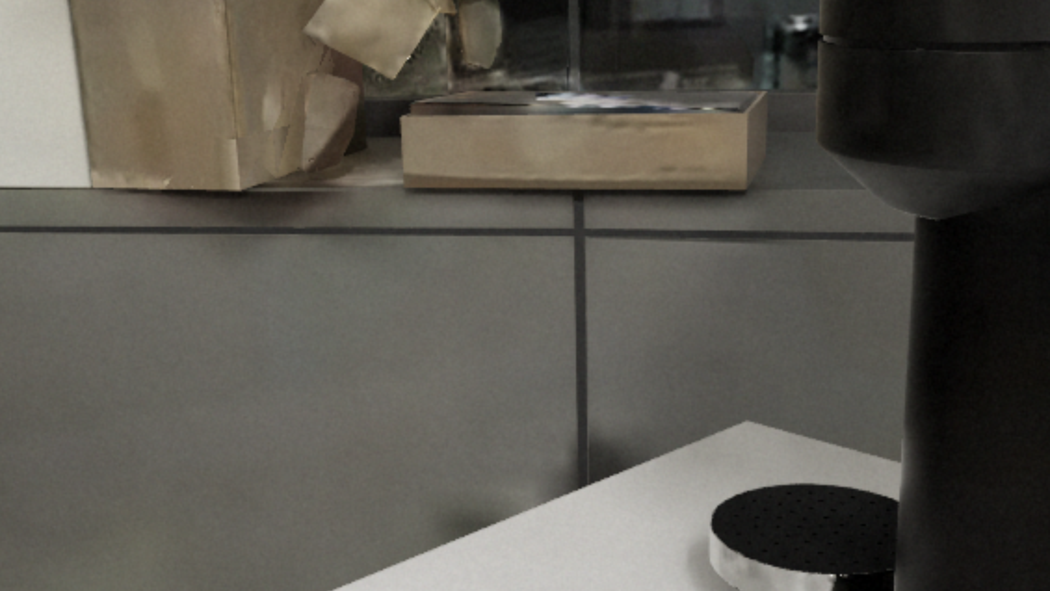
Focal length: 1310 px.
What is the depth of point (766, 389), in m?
1.232
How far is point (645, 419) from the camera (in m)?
1.279
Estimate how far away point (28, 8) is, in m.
1.359
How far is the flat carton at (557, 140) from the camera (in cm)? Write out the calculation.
True size: about 34.5 cm
Edge pixels: (401, 140), (765, 140)
Size in pixels = 765 - 401 = 364 px
Distance = focal length * true size / size in pixels = 1310 * 34.5 / 364 = 124.2 cm
